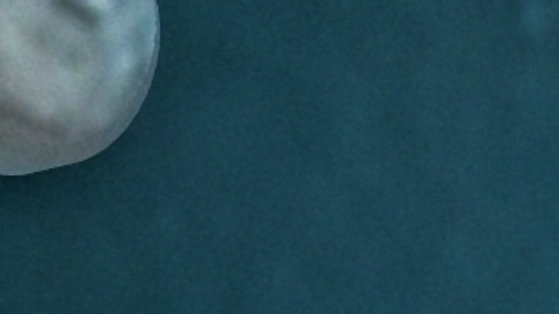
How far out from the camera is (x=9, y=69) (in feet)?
1.985

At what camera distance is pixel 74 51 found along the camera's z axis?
0.613 m

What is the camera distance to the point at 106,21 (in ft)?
2.024

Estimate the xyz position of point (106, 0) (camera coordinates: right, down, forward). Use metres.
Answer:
(-0.021, -0.019, 0.617)

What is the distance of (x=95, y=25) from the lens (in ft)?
2.019

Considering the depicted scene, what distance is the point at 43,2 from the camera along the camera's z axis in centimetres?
61.0

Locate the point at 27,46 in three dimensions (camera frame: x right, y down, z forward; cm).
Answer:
(-3.1, -1.3, 60.7)

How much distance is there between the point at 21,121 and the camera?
60.5 cm

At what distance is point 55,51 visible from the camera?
0.610 metres

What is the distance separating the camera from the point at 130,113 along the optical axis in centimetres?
62.0

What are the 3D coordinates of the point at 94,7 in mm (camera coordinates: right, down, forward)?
(-23, -18, 616)

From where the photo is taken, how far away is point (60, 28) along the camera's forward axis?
611mm

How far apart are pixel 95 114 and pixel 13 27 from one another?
0.016m
